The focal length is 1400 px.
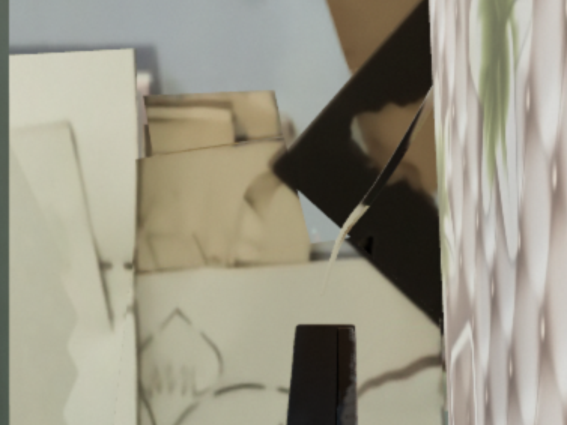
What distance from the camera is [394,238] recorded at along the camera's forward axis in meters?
1.705

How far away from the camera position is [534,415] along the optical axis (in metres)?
0.340

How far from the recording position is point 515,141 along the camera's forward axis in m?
0.362

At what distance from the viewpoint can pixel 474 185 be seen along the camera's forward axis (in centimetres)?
45.8

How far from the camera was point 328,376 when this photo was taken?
0.146 meters

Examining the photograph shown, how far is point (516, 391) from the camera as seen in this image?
0.371 metres

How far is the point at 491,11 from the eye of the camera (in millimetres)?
405

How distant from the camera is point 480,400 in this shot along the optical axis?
45.6cm
